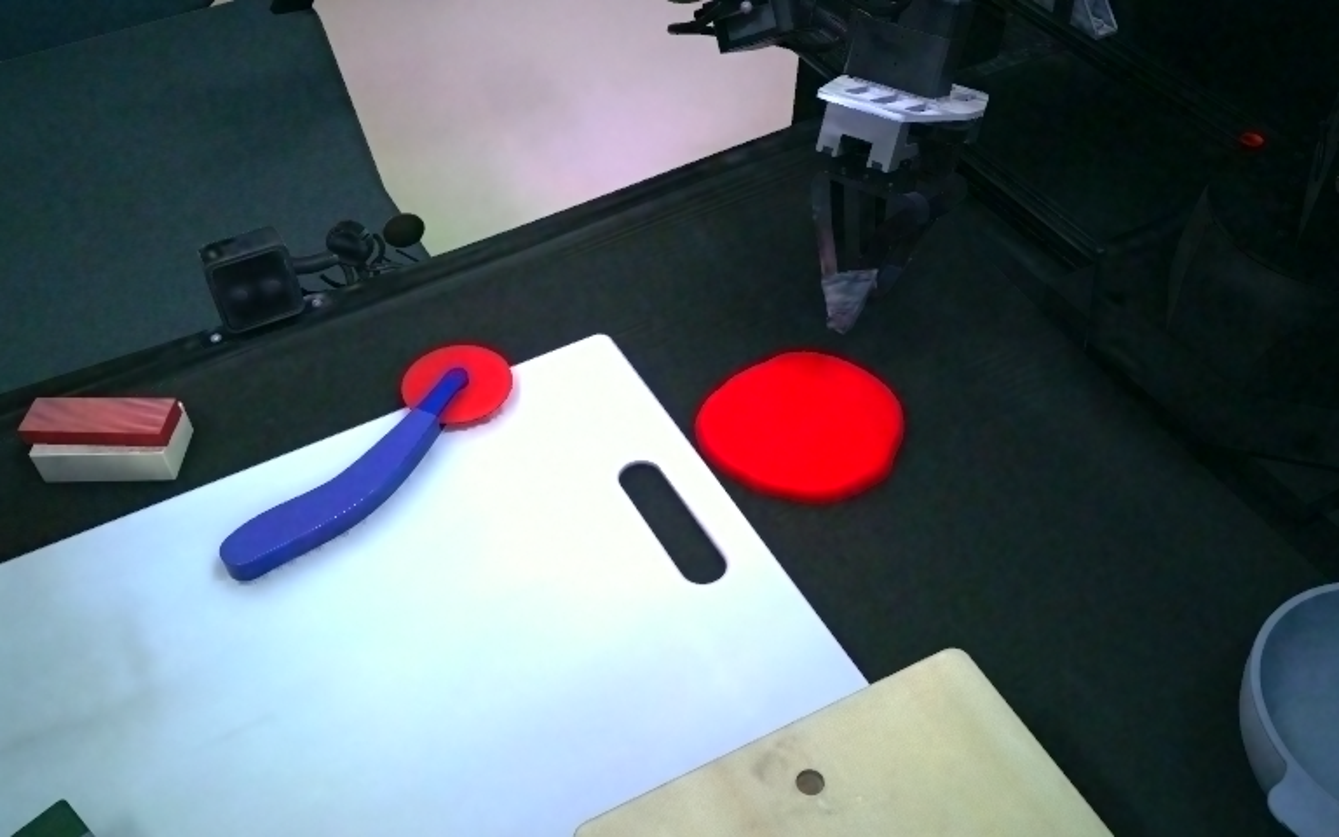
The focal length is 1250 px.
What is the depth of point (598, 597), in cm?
57.7
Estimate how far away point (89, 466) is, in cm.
63.6
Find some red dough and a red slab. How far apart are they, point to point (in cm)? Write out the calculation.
Red dough: at (787, 401), depth ≈ 65.6 cm
Red slab: at (98, 431), depth ≈ 62.6 cm
Offset across the image ≈ 34.8 cm
Depth offset = 65.6 - 62.6 = 3.0 cm
Distance = √(offset across the image² + depth offset²) = √(34.8² + 3.0²) = 34.9 cm
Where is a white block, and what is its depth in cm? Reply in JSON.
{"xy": [126, 461], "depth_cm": 63.3}
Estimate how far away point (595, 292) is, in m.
0.74
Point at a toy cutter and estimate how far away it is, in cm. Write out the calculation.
Location: (476, 379)
Edge pixels: (229, 575), (494, 353)
Apparent span = √((494 - 229)² + (575 - 353)²) = 346 px
Real span ≈ 18.2 cm
Depth = focal length × real span / apparent span = 1250 × 18.2 / 346 = 65.8 cm
